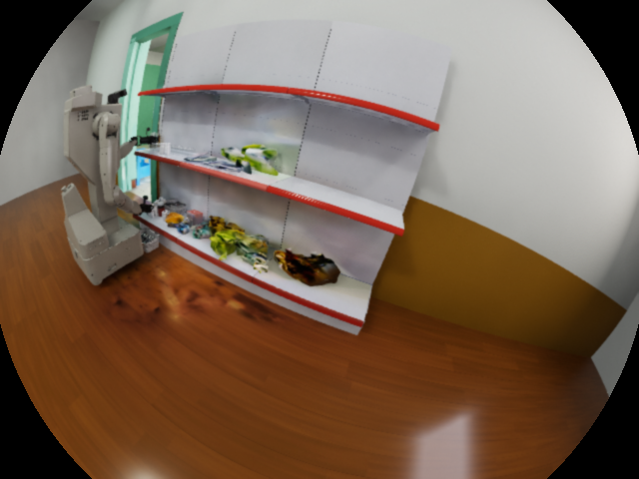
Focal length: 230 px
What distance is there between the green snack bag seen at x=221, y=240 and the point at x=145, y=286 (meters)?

Approx. 0.63 metres.

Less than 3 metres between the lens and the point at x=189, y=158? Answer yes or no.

Yes.

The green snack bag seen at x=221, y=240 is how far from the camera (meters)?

Approx. 1.42 metres.

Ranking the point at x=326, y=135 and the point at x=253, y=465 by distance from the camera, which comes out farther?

The point at x=326, y=135.

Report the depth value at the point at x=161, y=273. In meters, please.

Approx. 1.33 metres.

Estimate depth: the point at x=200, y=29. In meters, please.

Approx. 1.16 metres.

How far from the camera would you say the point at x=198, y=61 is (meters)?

Approx. 1.20 metres.

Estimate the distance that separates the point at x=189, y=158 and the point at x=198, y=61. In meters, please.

Approx. 0.85 metres.

